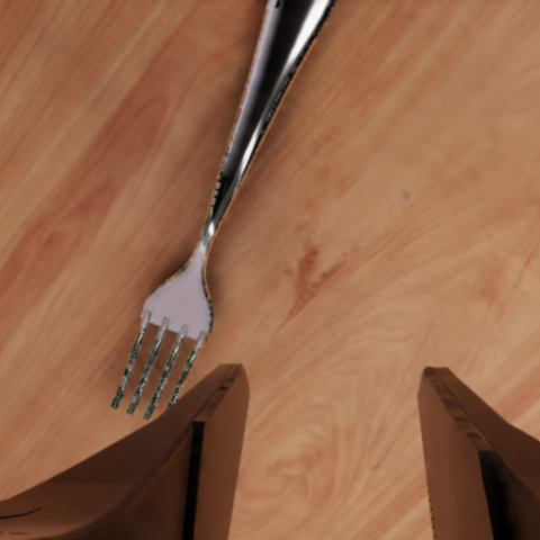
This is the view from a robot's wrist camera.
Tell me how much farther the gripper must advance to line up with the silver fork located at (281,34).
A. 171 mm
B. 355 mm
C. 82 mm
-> C
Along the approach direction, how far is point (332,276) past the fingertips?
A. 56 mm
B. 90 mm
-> A
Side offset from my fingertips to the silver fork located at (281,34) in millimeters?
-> Left: 14 mm.
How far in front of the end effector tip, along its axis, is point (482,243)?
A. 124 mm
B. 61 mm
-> B
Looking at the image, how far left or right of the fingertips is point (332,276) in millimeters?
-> Left: 2 mm.
